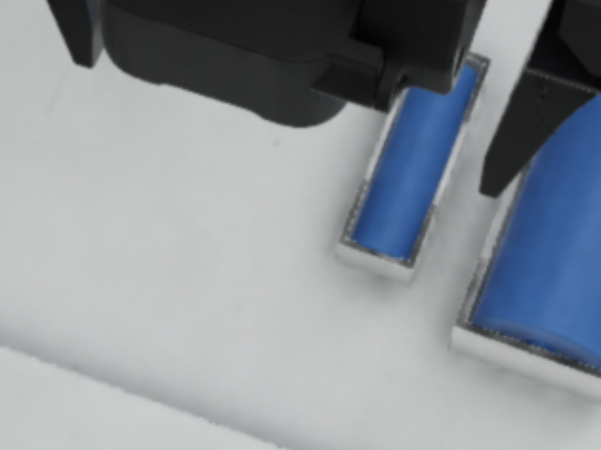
Given the spot at (56, 214) and the spot at (252, 35), return the one closer to the camera. -> spot at (252, 35)
How far off is the thin blue rod located at (416, 182) from whoever took this picture (millimeters)? -> 999
the spot at (573, 208) vs the spot at (350, 60), which is further away -> spot at (573, 208)
Estimate how far from the lens the spot at (531, 368) is. (in millimeters) -> 993
